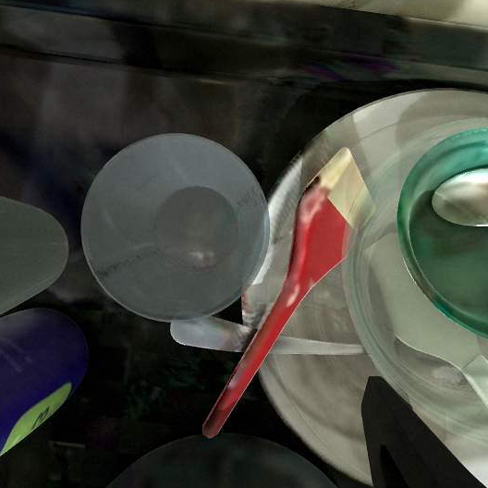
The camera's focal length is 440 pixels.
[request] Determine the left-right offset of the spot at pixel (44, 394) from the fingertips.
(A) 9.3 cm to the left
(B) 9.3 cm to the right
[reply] A
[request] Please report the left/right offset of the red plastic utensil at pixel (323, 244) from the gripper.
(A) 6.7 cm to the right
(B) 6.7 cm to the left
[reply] A
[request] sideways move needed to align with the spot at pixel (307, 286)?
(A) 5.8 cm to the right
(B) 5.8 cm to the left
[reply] A
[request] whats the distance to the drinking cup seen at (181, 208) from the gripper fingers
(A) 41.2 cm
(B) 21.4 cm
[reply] B
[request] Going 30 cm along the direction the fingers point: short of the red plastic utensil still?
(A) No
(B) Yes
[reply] A
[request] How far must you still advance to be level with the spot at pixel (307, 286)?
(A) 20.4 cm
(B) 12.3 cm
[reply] B
